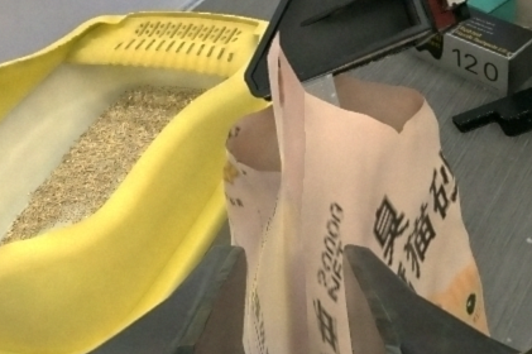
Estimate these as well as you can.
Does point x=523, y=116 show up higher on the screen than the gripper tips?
yes
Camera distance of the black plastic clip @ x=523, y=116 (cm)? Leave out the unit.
51.7
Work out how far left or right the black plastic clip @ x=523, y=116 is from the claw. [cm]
right by 20.9
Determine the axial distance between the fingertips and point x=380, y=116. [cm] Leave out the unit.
13.6
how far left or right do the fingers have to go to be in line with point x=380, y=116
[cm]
right by 4.7
